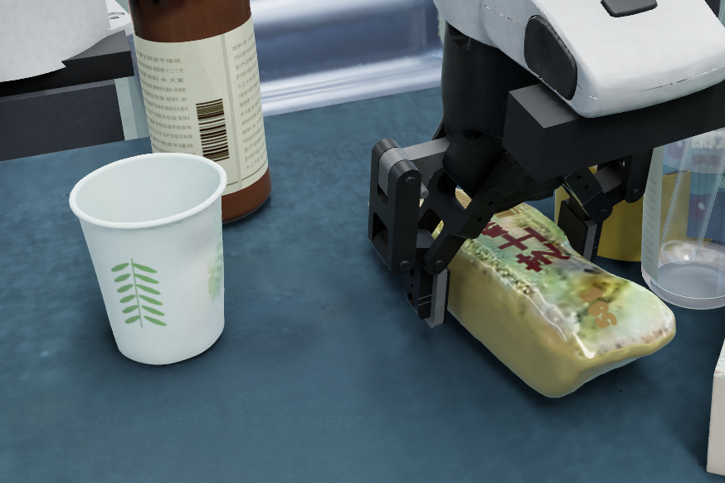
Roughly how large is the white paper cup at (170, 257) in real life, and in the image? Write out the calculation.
Real span ≈ 10.1 cm
Endpoints: (136, 156), (202, 351)
Apparent span = √((202 - 136)² + (351 - 156)²) = 206 px
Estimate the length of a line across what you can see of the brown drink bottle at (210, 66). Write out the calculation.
Real span ≈ 6.5 cm
Endpoints: (139, 75), (257, 61)
Apparent span = √((257 - 139)² + (75 - 61)²) = 119 px
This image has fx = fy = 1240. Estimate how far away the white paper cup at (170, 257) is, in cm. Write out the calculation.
Depth = focal length × real span / apparent span = 1240 × 10.1 / 206 = 60.8 cm
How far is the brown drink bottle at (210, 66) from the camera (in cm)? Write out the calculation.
Depth = focal length × real span / apparent span = 1240 × 6.5 / 119 = 67.7 cm
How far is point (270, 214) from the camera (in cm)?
72.3
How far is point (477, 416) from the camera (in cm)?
55.1
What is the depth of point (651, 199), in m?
0.60
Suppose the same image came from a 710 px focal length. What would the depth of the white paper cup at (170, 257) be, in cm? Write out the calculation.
Depth = focal length × real span / apparent span = 710 × 10.1 / 206 = 34.8 cm
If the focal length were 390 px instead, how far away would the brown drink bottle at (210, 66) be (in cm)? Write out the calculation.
Depth = focal length × real span / apparent span = 390 × 6.5 / 119 = 21.3 cm
